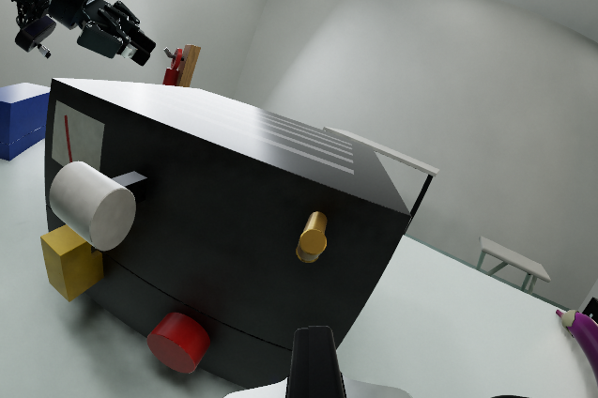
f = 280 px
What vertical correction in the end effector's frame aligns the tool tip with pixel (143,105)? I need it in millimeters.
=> In the gripper's own frame, the vertical correction needed to align with pixel (143,105) is 85mm up.
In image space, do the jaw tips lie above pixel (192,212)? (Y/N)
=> N.
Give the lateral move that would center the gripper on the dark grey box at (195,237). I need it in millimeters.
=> Looks like 44mm to the left.
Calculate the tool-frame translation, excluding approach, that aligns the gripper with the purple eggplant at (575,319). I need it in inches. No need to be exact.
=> It's 14in to the right and 5in down in the gripper's frame.
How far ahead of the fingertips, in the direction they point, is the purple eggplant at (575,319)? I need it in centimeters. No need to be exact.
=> Around 15cm forward.
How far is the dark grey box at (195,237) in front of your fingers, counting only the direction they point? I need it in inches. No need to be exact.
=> 1in ahead.
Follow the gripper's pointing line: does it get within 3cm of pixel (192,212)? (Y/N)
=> N.
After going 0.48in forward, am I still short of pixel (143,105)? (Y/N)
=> Y.
